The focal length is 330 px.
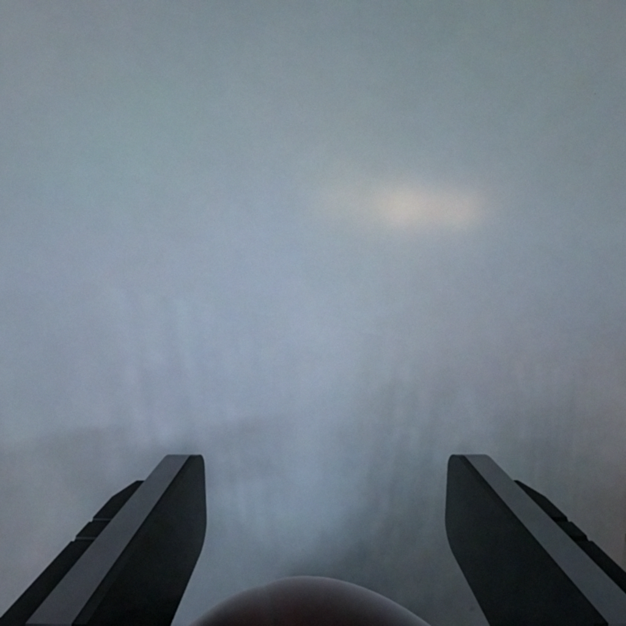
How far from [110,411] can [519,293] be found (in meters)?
0.16

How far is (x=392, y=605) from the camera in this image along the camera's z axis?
64mm

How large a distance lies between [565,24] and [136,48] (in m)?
0.15

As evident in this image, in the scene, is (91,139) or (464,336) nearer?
(91,139)

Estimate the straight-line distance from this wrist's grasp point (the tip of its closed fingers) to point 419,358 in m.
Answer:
0.07

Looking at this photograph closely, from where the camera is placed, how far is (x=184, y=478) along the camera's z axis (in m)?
0.06

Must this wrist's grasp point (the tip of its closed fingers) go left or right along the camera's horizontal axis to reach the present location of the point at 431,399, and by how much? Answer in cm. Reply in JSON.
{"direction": "right", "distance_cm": 4.5}

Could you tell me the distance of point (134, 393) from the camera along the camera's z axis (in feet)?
0.33

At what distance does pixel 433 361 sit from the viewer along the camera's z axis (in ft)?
0.43

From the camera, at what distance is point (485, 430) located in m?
0.14

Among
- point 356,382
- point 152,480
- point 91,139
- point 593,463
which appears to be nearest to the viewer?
point 152,480

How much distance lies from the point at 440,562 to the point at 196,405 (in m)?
0.13

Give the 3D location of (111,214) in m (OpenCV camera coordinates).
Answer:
(-0.056, -0.028, 0.093)

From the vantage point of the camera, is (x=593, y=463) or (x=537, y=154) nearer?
(x=537, y=154)

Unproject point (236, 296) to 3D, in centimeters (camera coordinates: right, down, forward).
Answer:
(-2.5, -0.5, 10.6)

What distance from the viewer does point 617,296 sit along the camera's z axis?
156 millimetres

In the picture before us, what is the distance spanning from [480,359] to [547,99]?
4.13 inches

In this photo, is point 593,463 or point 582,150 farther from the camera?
point 593,463

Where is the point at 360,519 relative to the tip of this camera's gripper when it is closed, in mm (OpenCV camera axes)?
(16, 42, 61)

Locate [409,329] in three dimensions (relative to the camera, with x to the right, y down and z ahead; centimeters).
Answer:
(3.7, 0.6, 12.6)

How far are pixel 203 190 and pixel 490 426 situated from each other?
5.80 inches

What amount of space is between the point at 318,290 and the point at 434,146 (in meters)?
0.07

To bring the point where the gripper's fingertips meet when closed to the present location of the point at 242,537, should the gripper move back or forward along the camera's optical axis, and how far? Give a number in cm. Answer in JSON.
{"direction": "forward", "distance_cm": 4.8}

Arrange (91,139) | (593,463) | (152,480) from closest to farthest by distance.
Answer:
(152,480) → (91,139) → (593,463)

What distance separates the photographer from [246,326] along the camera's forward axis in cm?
10.8

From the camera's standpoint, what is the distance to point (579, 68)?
13.1 cm

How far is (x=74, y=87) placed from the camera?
0.09 metres
